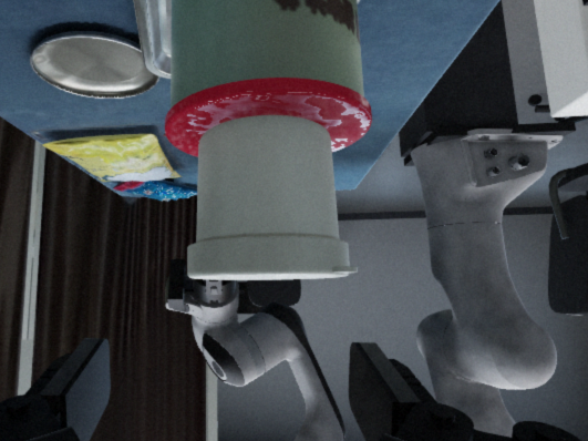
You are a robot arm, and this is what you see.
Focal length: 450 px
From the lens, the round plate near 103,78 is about 49.8 cm away.
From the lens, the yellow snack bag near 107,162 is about 69.7 cm away.
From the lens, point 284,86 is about 12.5 cm away.
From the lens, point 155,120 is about 63.8 cm away.
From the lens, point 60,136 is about 67.4 cm away.
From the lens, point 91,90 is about 51.5 cm away.
